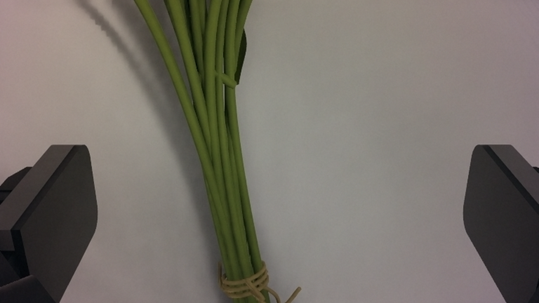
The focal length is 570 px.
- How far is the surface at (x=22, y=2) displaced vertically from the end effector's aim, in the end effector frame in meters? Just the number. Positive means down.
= -0.016
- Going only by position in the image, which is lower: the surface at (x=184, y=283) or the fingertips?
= The surface at (x=184, y=283).
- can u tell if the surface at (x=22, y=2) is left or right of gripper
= left
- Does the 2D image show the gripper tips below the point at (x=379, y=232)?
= No.
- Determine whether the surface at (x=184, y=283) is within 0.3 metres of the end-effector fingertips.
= Yes.
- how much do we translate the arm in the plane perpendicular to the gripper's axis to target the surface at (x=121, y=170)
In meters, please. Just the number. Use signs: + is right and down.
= [-0.071, 0.057]
